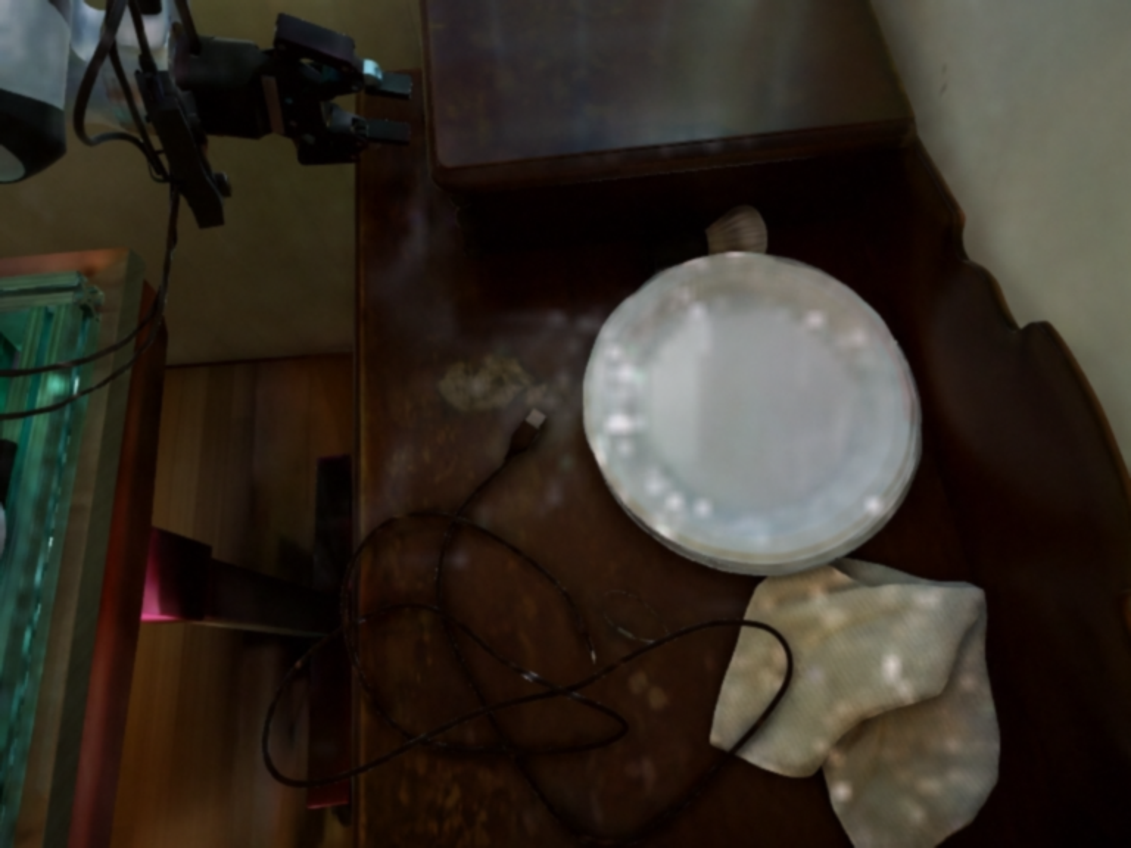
From where the picture was taken, the black cable is about 0.542 meters away.
The true width of the plate at column 710, row 455 is 0.250 meters.
The camera sees the cream cloth at a depth of 0.436 meters.
